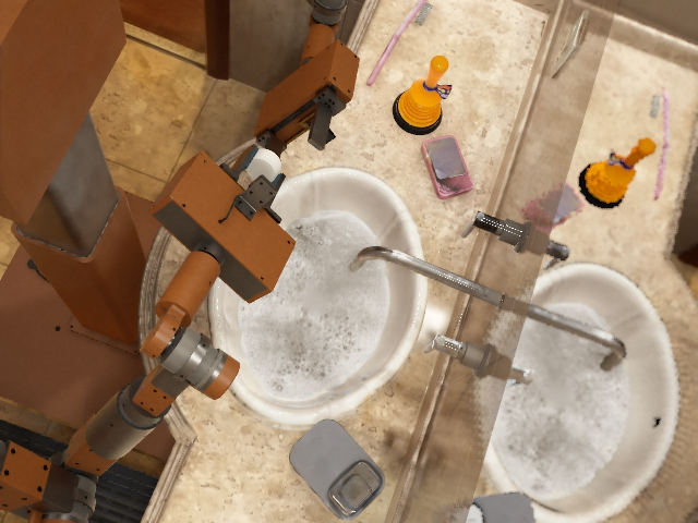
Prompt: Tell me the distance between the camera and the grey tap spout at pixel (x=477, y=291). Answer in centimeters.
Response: 114.8

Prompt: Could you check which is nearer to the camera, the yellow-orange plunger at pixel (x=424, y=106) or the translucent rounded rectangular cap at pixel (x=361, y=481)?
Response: translucent rounded rectangular cap

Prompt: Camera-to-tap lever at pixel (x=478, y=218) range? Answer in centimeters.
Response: 116.4

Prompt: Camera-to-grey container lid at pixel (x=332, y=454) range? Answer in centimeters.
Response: 120.3

